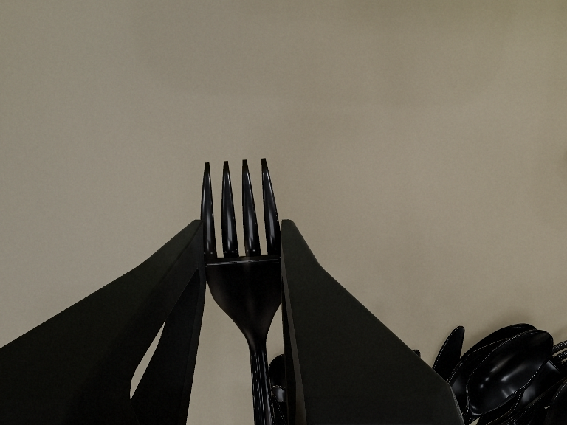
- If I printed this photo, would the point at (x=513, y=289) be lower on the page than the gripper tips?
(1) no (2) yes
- (2) yes
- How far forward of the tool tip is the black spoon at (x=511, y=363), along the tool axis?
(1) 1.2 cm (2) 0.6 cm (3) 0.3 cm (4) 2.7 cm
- (4) 2.7 cm
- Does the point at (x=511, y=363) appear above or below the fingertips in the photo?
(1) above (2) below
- (2) below
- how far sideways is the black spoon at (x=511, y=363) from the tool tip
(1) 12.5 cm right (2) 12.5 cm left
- (1) 12.5 cm right
